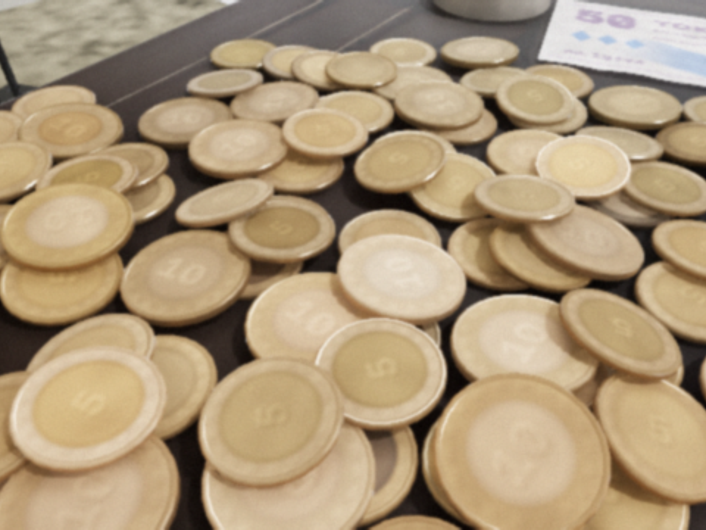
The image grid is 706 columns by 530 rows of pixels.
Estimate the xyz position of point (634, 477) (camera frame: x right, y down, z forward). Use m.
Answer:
(0.044, 0.033, 0.094)

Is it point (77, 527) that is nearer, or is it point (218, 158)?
point (77, 527)

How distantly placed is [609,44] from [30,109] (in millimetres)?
198

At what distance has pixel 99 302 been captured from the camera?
130 millimetres

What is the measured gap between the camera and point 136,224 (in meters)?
0.151

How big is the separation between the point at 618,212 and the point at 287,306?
85mm

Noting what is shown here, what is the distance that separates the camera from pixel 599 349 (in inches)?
4.20

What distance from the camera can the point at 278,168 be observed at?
6.53 inches

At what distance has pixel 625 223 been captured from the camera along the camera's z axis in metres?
0.146

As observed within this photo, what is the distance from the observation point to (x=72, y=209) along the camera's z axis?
0.142 m

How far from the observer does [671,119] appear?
6.95 inches

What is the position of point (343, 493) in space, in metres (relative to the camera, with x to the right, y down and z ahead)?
(-0.001, 0.035, 0.095)

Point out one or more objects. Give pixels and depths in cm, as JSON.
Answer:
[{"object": "heaped coin", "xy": [374, 377], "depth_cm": 10.9}]

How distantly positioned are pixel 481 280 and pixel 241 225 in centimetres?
5.5

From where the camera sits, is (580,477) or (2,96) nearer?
(580,477)

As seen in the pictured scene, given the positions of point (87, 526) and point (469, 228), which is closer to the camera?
point (87, 526)

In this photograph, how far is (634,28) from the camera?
0.769 feet

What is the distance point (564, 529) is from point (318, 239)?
0.252ft
